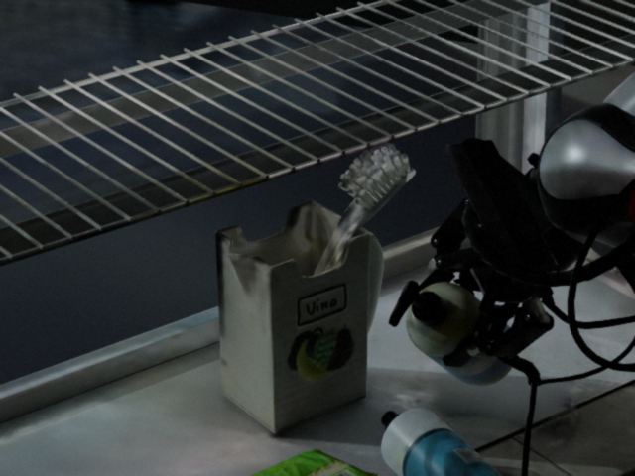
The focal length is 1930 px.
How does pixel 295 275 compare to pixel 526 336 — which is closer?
pixel 526 336

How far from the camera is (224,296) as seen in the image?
1.797m

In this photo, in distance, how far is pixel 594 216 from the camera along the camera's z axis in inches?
55.11

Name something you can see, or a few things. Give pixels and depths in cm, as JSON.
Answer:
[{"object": "white jug", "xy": [269, 321], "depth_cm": 174.1}, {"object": "utensil", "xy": [377, 170], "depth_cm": 175.7}]

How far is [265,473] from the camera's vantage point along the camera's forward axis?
1706 mm

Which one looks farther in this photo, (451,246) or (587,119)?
(451,246)

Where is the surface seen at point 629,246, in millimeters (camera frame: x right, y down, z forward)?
(229, 6, 1412)

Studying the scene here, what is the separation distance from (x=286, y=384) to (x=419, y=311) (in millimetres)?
194

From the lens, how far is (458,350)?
165.6 centimetres

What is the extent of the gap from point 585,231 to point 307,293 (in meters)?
0.393

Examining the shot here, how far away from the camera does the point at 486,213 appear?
5.022 feet

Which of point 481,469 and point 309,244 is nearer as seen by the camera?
point 481,469

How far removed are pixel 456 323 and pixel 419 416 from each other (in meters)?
0.104

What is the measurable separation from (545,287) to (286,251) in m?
0.392

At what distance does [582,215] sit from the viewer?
1.407 metres

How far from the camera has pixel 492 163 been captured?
155.8 cm

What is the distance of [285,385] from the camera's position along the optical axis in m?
1.778

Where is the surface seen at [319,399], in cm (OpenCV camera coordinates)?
(0.2, 15.2, 181.3)
